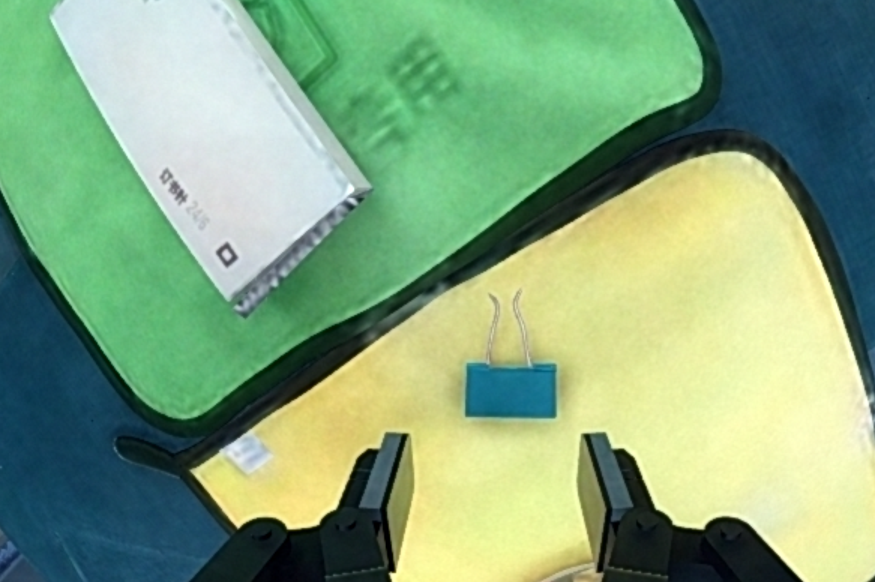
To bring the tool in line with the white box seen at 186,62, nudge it left.
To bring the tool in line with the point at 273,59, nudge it left.
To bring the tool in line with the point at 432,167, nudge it left.
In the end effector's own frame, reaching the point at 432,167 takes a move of 21 mm left, 80 mm up and 50 mm forward.
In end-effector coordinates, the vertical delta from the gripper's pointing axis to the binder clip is 4 mm up.
